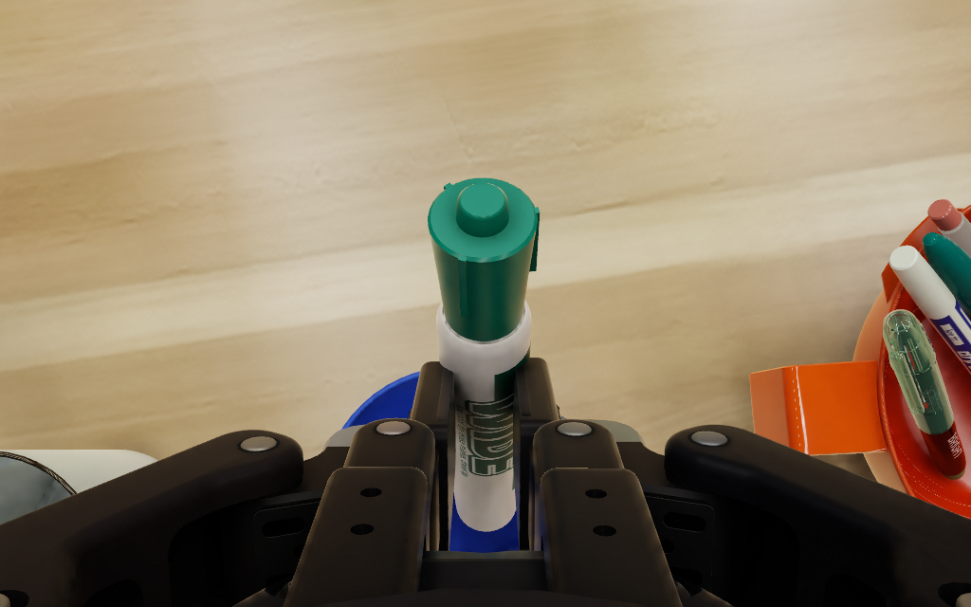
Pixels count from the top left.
For the marker located at (954, 330) versus the highlighter located at (949, 453), the item nearer the tool tip is the marker.
